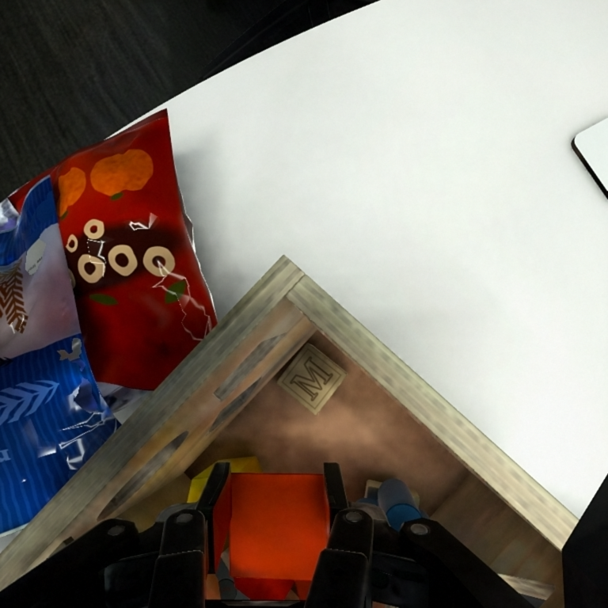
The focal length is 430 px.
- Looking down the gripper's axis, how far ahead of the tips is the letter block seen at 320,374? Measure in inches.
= 2.4
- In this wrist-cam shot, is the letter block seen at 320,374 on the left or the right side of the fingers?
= right
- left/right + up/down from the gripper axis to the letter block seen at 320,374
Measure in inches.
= 0.8 to the right / 1.2 up
